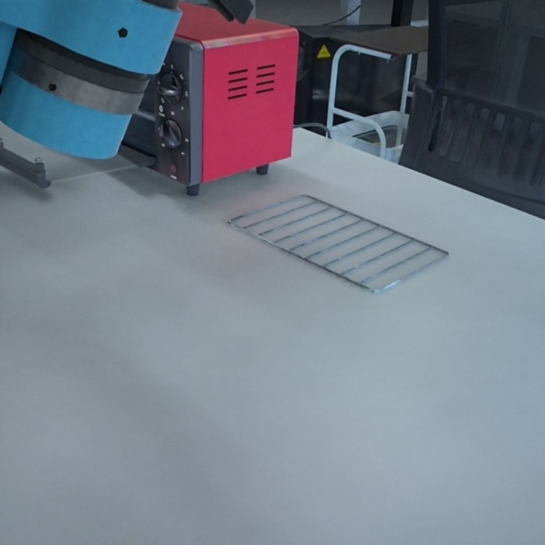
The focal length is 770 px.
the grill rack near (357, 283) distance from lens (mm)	802
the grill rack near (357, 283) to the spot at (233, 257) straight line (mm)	141
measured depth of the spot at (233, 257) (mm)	847
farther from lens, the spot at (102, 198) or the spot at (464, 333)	spot at (102, 198)
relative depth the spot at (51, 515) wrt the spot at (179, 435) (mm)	-77
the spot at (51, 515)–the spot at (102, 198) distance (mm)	538
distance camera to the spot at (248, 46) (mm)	929
